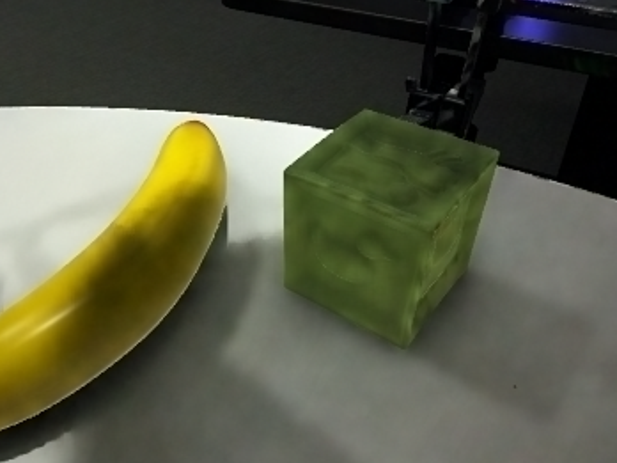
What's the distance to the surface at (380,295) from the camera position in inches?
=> 8.2 inches.
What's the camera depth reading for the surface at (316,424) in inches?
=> 7.3 inches.
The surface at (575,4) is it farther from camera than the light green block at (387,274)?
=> Yes.
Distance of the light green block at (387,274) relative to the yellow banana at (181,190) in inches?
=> 3.2 inches.
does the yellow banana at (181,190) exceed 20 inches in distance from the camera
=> No.
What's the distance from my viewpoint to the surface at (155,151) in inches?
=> 12.2 inches.
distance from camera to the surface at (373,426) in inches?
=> 7.3 inches.
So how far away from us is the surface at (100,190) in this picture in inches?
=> 11.1 inches.
